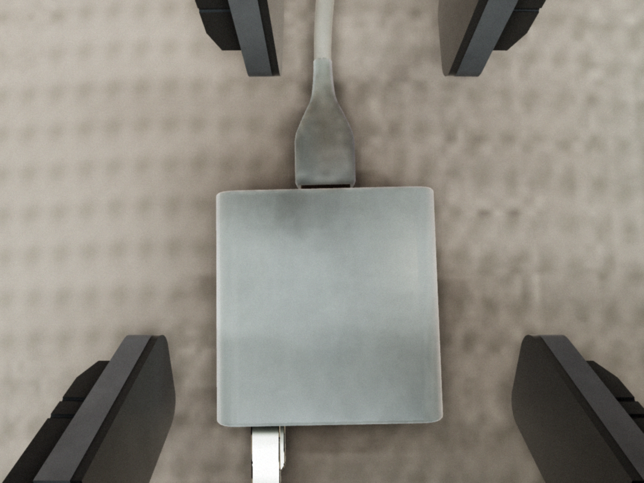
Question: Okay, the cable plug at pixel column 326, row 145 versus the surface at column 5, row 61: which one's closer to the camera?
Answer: cable plug at pixel column 326, row 145

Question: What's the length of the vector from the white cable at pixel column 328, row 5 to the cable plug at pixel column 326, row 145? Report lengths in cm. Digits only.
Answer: 3.3

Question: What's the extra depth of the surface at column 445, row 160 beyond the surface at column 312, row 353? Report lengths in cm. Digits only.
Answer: 3.2

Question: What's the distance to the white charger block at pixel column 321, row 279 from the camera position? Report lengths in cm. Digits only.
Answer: 10.5

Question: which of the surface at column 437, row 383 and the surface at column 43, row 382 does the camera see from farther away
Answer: surface at column 43, row 382

